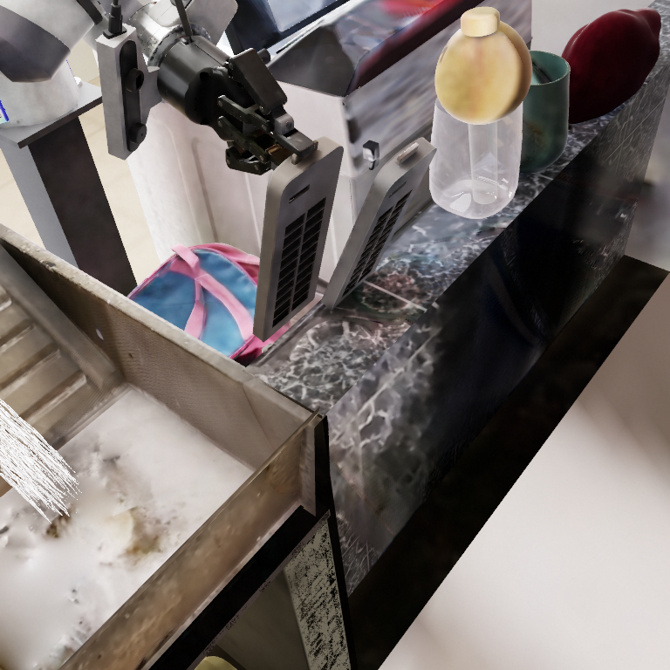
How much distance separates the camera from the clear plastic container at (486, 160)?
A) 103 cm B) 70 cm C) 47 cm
A) 103 cm
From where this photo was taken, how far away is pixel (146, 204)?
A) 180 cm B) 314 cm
A) 180 cm
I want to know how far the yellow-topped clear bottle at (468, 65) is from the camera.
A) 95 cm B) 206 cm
A) 95 cm
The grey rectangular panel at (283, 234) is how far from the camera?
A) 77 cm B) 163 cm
A) 77 cm
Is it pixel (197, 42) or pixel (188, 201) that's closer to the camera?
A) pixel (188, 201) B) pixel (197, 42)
B) pixel (197, 42)
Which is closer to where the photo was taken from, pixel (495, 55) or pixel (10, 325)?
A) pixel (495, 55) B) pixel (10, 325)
A) pixel (495, 55)
